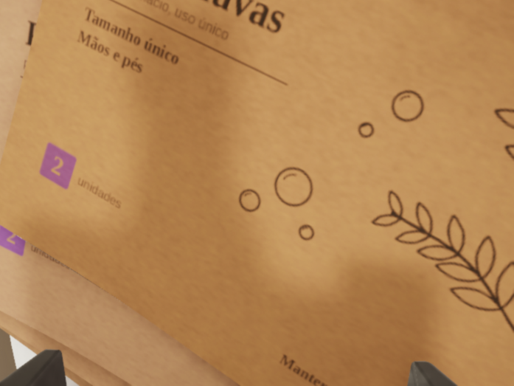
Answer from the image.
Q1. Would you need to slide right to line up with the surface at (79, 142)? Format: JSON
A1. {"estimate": false}

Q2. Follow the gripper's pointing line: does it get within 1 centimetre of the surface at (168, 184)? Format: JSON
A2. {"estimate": false}

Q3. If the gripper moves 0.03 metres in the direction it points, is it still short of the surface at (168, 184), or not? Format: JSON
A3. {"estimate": true}

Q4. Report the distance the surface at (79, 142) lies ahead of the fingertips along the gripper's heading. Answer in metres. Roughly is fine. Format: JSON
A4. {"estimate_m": 0.08}

